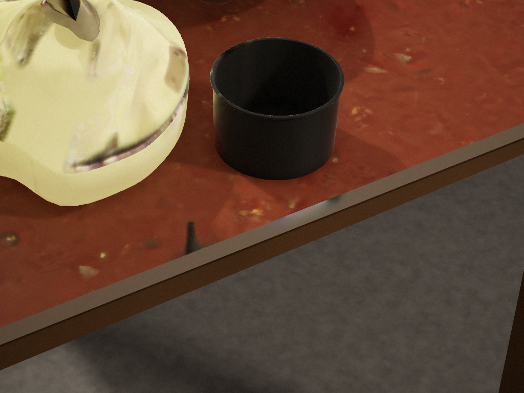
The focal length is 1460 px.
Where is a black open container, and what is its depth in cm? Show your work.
Location: (286, 104)
Opposite edges: (213, 108), (338, 108)
Apparent size = 338 - 213 = 125 px
Real size ~ 10.4 cm
Depth = focal length * real size / apparent size = 1460 * 10.4 / 125 = 121.5 cm
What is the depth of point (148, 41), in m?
1.25
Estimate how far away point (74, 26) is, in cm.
120.8
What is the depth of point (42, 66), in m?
1.20
